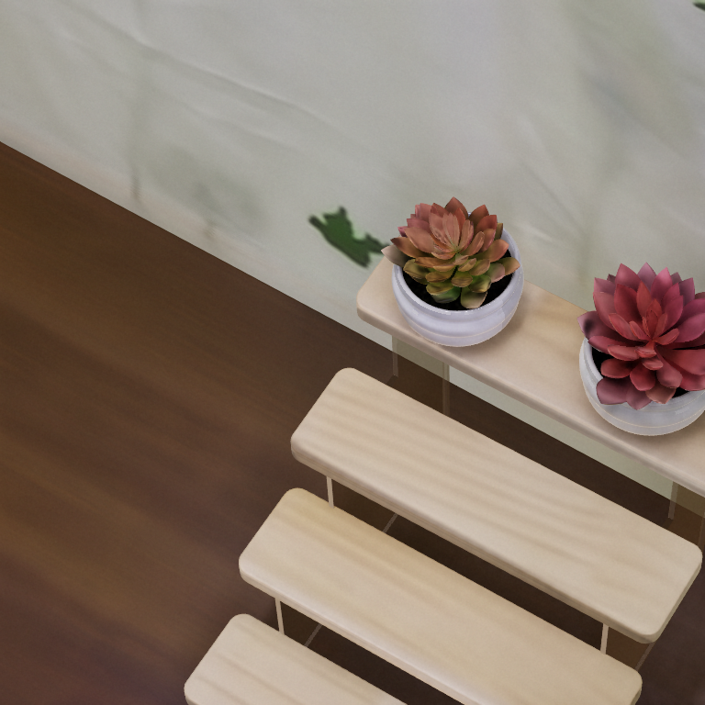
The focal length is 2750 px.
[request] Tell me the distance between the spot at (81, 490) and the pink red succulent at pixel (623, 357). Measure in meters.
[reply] ~0.38 m
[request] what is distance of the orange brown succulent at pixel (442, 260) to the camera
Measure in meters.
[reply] ~1.25 m
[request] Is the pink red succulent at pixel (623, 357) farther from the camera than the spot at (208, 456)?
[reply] no
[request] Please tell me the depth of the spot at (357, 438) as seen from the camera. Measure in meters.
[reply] ~1.31 m
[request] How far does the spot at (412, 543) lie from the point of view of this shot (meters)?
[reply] ~1.44 m
